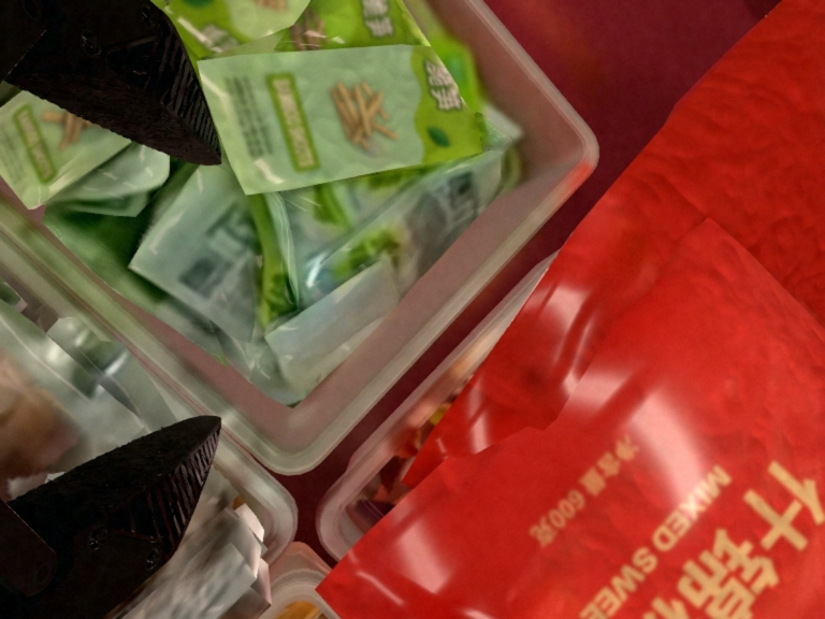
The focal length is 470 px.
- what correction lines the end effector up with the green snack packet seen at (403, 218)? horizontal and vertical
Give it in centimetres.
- 5.1 centimetres to the right; 4.9 centimetres up.
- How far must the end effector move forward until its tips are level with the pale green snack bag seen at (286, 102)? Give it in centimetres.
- 8.1 centimetres.
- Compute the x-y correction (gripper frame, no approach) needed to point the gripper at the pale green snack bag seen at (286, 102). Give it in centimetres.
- 0.8 centimetres to the left; 10.8 centimetres up.
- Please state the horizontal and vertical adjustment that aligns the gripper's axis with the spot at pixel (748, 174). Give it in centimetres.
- 26.5 centimetres to the right; 7.0 centimetres up.
